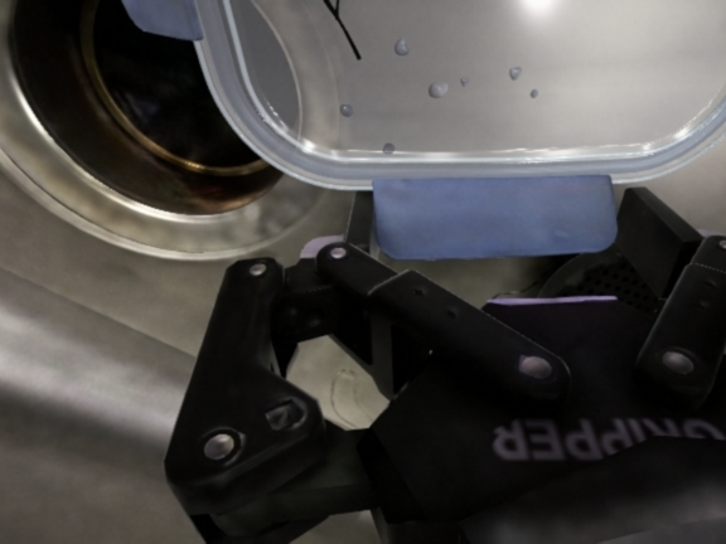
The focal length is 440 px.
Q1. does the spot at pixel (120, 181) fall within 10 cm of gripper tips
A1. no

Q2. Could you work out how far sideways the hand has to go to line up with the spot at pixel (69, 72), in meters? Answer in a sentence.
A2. The left-right offset of the spot at pixel (69, 72) with respect to the end effector is 0.15 m left.

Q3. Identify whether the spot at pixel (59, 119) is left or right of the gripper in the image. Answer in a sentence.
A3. To line up with the spot at pixel (59, 119), the gripper must shift left.

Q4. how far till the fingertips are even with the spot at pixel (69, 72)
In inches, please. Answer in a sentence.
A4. The forward offset of the spot at pixel (69, 72) from the gripper's fingertips along the tool axis is 1 in.

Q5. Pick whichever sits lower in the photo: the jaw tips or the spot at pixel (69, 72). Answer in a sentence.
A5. The jaw tips are lower in the photo.

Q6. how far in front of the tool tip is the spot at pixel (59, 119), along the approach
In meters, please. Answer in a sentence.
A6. The gripper's remaining advance to be level with the spot at pixel (59, 119) is 0.01 m.

